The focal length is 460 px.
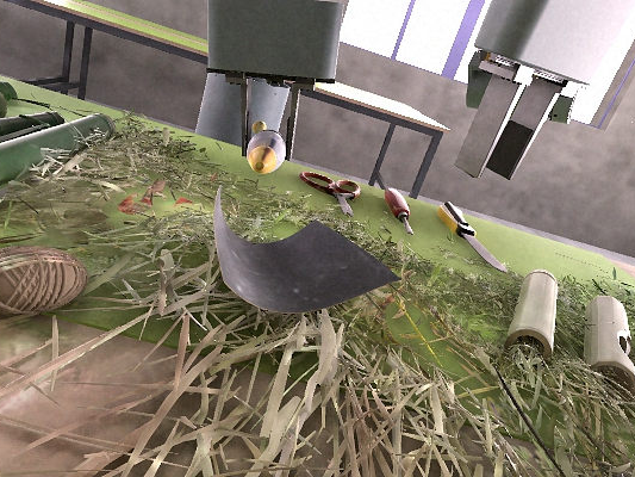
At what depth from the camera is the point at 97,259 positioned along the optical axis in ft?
1.02

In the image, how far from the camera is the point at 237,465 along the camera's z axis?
7.92 inches

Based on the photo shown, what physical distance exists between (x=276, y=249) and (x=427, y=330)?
0.445 feet

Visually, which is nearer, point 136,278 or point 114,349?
point 114,349

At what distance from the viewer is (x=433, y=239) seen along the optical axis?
0.59 m

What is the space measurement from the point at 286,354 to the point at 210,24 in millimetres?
434

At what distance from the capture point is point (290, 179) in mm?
640

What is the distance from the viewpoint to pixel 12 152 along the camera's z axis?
0.35 meters

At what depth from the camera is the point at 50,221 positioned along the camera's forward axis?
336 mm

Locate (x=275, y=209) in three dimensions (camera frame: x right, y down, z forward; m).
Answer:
(-0.045, -0.031, 0.493)

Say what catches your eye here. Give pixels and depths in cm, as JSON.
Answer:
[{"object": "dark grey sheet", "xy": [311, 267], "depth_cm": 34.6}, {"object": "red handled shears", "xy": [346, 193], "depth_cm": 63.1}]

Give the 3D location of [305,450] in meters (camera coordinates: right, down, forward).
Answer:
(-0.006, 0.101, 0.221)

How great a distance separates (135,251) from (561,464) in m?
0.29

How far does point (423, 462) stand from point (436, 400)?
0.114 feet

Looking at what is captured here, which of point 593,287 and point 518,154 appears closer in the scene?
point 518,154

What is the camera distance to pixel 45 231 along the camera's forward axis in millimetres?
321

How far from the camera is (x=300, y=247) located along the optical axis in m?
0.38

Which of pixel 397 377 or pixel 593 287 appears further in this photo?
pixel 593 287
